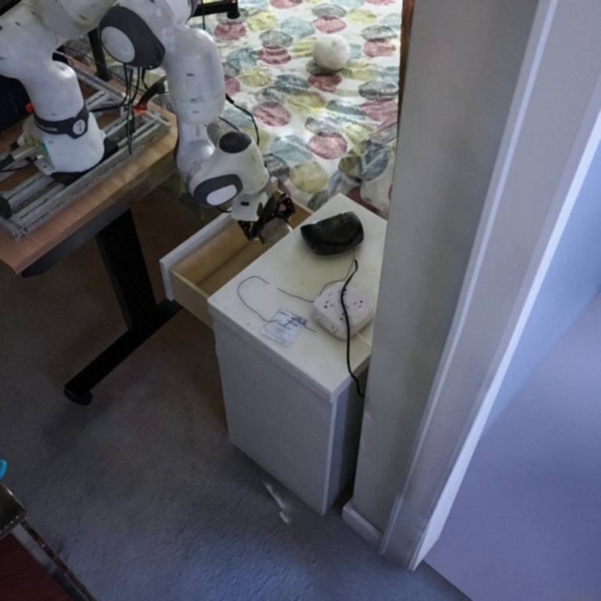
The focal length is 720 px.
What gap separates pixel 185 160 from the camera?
1.596m

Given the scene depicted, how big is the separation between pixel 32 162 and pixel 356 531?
1255 millimetres

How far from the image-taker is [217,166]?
1.545m

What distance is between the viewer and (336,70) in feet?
7.992

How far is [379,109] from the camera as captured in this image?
2.317 metres

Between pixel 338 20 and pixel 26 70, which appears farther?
pixel 338 20

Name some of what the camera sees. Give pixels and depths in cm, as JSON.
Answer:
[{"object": "black alarm clock", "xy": [339, 228], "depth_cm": 164.0}, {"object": "white power strip", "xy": [329, 306], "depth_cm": 151.2}, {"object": "white wet wipe packet", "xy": [277, 334], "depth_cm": 151.2}]

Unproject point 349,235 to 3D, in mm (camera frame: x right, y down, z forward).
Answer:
(111, -148, 1631)

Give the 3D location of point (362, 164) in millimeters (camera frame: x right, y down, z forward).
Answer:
(170, -371, 1966)

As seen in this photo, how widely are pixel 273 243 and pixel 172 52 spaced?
2.035ft

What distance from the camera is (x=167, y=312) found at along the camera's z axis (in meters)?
2.228

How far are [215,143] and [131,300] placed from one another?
0.583m

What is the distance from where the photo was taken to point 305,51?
2.504 meters

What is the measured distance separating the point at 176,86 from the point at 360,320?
58.6 cm

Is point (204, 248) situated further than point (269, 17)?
No

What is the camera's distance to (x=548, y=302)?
1.719m

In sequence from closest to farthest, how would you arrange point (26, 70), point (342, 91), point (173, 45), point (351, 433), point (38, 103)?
1. point (173, 45)
2. point (26, 70)
3. point (38, 103)
4. point (351, 433)
5. point (342, 91)

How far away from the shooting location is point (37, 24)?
1.434 metres
